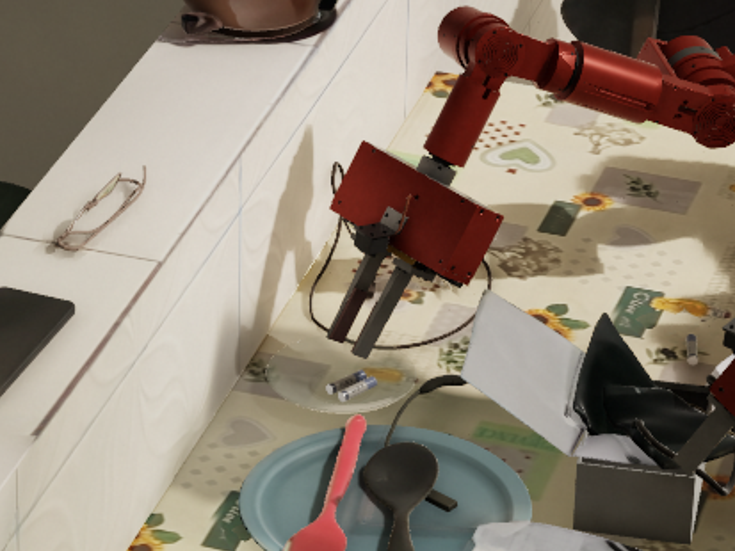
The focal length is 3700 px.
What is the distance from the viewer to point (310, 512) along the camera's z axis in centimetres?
333.3

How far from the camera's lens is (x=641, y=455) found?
129.85 inches

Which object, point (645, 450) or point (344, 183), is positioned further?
point (344, 183)

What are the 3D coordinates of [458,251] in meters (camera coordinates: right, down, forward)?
(0.084, -0.022, 3.421)

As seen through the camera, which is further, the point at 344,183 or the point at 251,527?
the point at 344,183

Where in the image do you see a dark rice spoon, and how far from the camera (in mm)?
(417,475), 3371 mm

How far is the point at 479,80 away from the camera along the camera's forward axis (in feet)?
11.361

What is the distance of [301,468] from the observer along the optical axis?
11.139 feet

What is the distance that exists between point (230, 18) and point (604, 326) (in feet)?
1.649

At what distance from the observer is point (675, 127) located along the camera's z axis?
3592mm

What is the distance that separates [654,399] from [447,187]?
28.1 centimetres

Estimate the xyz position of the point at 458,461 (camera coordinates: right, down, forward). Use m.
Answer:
(0.084, 0.171, 3.407)

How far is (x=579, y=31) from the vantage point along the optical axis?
14.315 feet

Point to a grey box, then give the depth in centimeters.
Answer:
(508, 343), 335.2 centimeters

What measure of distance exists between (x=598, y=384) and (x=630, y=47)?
3.483 feet

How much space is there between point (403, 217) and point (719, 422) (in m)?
0.514

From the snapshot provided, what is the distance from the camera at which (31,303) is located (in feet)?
10.354

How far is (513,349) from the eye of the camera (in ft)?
10.992
